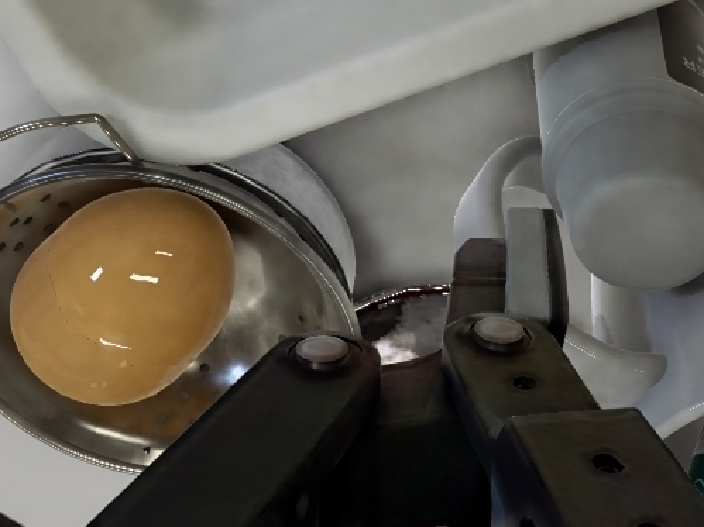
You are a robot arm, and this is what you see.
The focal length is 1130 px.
What's the distance to the brown egg near (89, 341) from the camera position? Reply in plain English.
Answer: About 10.3 inches.
What's the distance to the surface at (421, 326) from the camera position? Reply in plain English.
Answer: About 12.2 inches.
What's the distance to the surface at (404, 258) from the camera position? Reply in plain English.
Answer: About 12.0 inches.
What's the distance to the surface at (388, 475) from the camera position? Reply in plain English.
Answer: About 4.6 inches.
What's the distance to the surface at (686, 35) from the camera position? Reply in plain English.
Answer: About 8.8 inches.
What's the distance to the surface at (318, 288) from the camera position? Reply in plain English.
Answer: About 11.5 inches.
What's the straight distance from the brown egg near (89, 341) over to the surface at (421, 326)? Reply in plain English.
Answer: They're about 3.6 inches apart.
Estimate the distance between the camera and the surface at (684, 10). Reply in plain English.
Answer: That's 9.1 inches.
